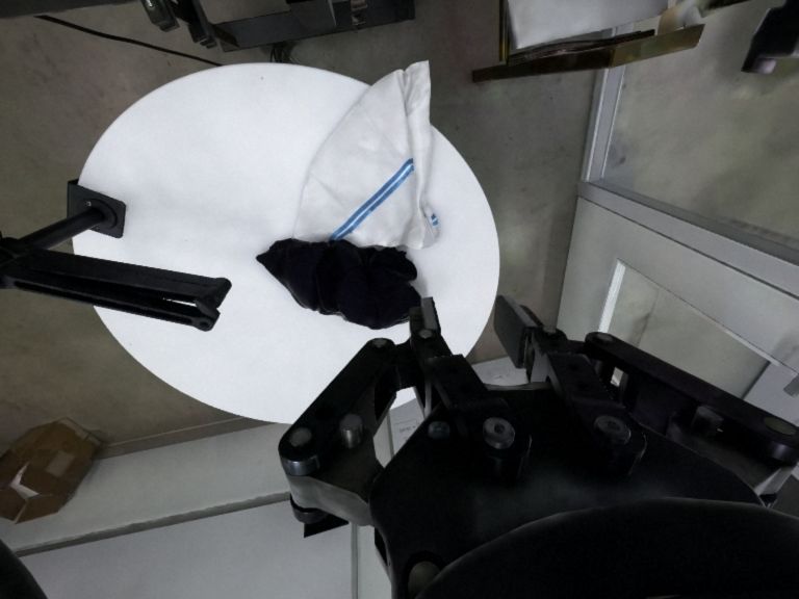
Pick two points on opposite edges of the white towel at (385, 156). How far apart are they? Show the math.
Actual size ≈ 21.0 cm
Edges: (314, 160), (430, 154)
Size in pixels = sqrt((430 - 314)^2 + (160 - 154)^2) = 116 px
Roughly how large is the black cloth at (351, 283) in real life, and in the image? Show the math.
Actual size ≈ 31.3 cm
Edges: (268, 271), (419, 293)
Size in pixels = sqrt((419 - 268)^2 + (293 - 271)^2) = 153 px
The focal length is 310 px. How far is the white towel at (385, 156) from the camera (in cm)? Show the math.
Distance = focal length * actual size / size in pixels = 310 * 21.0 / 116 = 56.1 cm
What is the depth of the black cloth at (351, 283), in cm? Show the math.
Distance = focal length * actual size / size in pixels = 310 * 31.3 / 153 = 63.4 cm
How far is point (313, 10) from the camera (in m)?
0.717
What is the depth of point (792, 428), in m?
0.077
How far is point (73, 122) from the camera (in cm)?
105.2
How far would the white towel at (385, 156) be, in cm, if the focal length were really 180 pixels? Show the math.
Distance = focal length * actual size / size in pixels = 180 * 21.0 / 116 = 32.6 cm
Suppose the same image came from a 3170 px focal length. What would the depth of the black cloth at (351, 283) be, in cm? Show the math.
Distance = focal length * actual size / size in pixels = 3170 * 31.3 / 153 = 648.5 cm
